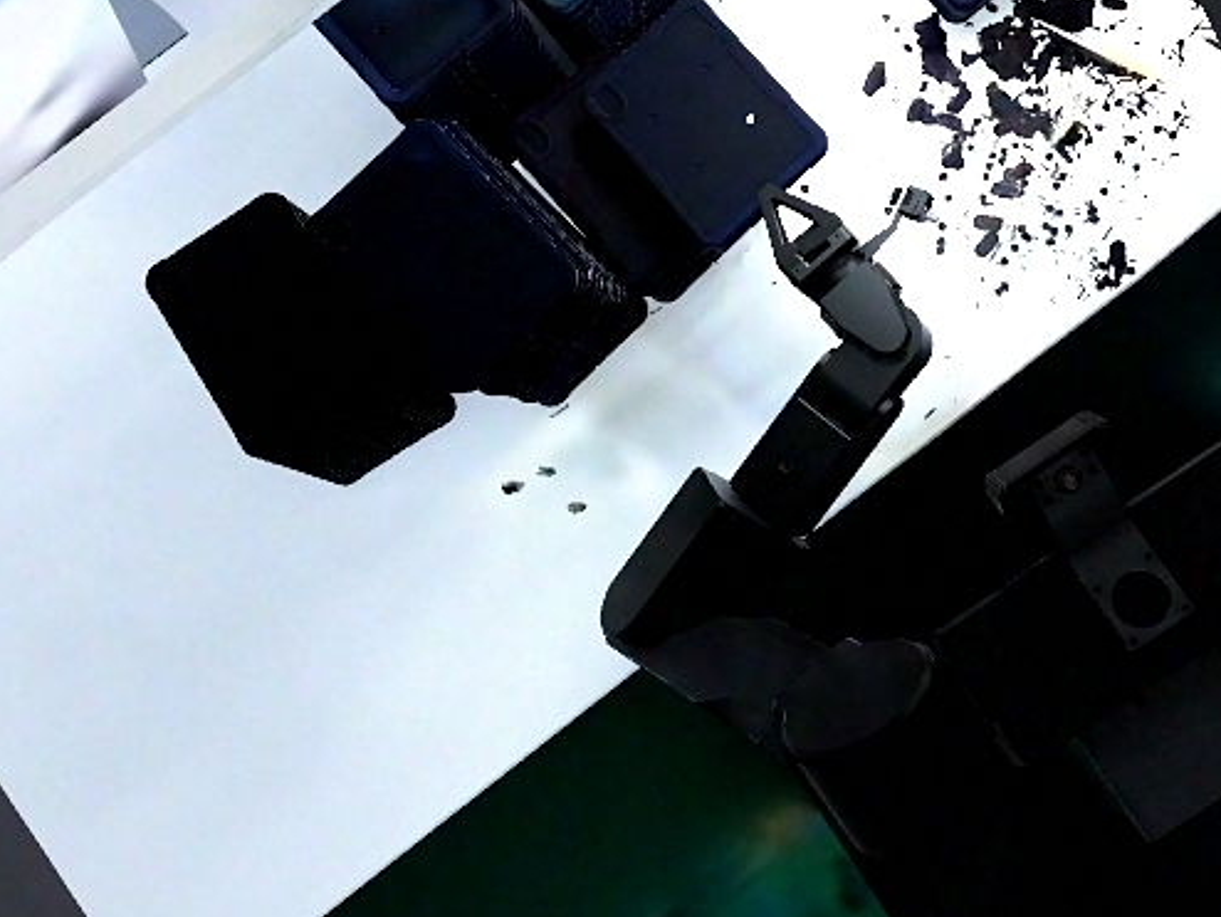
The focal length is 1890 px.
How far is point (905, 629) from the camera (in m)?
2.269
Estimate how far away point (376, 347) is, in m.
1.638
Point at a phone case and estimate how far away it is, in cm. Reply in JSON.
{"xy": [695, 100], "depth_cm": 170.5}
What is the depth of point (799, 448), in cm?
161.7
